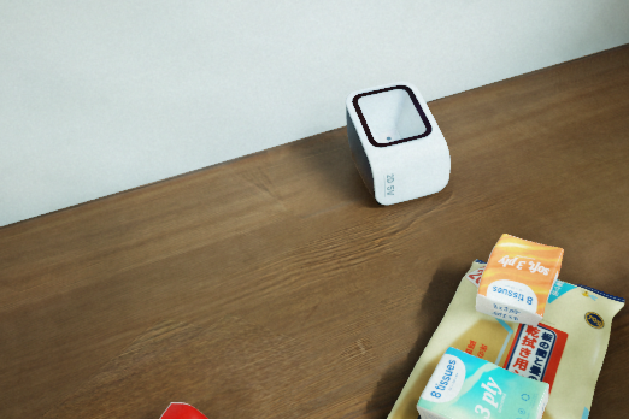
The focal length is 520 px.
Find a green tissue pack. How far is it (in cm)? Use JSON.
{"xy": [491, 405], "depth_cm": 33.2}
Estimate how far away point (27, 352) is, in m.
0.463
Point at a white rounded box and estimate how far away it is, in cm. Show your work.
Location: (395, 131)
Edges: (383, 85), (411, 199)
Size in pixels = √((411 - 383)² + (199 - 85)²) = 117 px
Actual size ≈ 13.8 cm
Distance = focal length · actual size / size in pixels = 520 · 13.8 / 117 = 61.3 cm
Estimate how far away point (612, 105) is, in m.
0.701
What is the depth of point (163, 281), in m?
0.516
